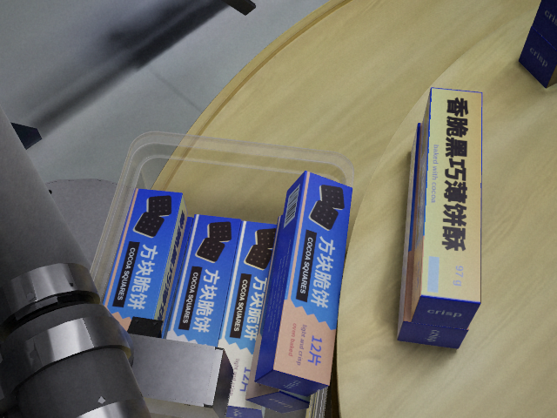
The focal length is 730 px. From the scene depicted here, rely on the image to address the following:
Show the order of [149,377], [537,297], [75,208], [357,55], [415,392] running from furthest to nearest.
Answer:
[75,208], [357,55], [537,297], [415,392], [149,377]

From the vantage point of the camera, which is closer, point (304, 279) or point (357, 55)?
point (304, 279)

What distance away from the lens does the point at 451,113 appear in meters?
0.655

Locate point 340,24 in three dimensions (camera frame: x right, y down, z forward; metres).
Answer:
(0.089, -0.264, 1.054)

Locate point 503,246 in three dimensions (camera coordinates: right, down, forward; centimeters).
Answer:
(21.4, 3.6, 70.0)

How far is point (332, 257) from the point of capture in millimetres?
706

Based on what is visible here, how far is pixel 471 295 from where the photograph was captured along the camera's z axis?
1.856 feet

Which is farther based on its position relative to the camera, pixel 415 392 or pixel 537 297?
pixel 537 297

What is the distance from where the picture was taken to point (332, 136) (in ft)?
3.134

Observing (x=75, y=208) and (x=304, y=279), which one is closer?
(x=304, y=279)

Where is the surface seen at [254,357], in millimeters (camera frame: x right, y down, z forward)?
(-24, 148, 734)

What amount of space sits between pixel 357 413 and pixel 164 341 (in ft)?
0.617

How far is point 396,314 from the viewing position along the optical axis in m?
0.668

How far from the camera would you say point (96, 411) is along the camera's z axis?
35.6 centimetres

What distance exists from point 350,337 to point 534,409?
166mm

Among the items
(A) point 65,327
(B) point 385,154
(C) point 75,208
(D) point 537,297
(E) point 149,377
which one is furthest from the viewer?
(C) point 75,208

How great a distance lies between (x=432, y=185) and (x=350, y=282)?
12.8 centimetres

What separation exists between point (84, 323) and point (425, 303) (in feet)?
0.962

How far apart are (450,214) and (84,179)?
851 millimetres

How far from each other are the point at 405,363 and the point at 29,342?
1.216 feet

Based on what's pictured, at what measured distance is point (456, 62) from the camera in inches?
32.19

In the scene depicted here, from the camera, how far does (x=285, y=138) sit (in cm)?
95.6

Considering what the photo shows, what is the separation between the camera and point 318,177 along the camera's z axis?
0.741 m
